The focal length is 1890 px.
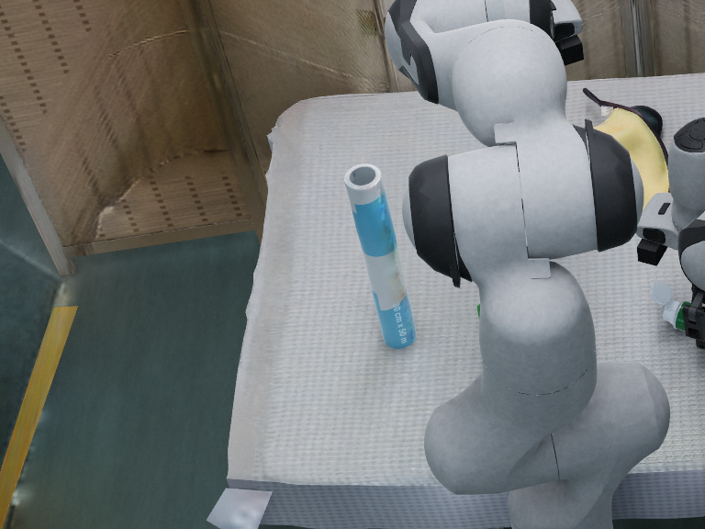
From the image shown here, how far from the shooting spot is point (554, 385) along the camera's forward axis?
176.6 cm

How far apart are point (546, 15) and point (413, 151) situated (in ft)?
2.528

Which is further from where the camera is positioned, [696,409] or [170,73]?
[170,73]

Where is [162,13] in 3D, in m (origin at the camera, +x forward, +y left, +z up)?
(3.333, 0.333, 0.442)

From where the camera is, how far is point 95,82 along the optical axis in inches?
135.38

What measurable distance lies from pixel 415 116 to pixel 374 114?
0.063 metres

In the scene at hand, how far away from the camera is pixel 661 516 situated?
238.6cm

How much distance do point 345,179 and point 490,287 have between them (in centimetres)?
63.3

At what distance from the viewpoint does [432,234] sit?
170.7 centimetres

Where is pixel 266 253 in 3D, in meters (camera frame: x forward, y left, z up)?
(2.702, 0.122, 0.015)

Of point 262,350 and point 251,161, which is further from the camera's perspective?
point 251,161

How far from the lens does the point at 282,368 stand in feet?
8.352

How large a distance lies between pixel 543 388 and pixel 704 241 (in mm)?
439

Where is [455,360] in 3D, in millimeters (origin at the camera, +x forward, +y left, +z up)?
(2498, -136, -126)

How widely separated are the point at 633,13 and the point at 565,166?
1.574 meters

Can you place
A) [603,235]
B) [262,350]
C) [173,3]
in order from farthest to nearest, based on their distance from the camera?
[173,3]
[262,350]
[603,235]

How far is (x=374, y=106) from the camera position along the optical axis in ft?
9.448

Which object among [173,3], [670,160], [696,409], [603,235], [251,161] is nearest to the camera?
[603,235]

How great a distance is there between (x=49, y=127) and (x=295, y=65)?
1.961 feet

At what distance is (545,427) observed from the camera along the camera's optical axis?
6.041 feet

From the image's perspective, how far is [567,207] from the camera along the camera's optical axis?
1.688m

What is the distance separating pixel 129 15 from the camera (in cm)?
333.2

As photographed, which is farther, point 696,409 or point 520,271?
point 696,409
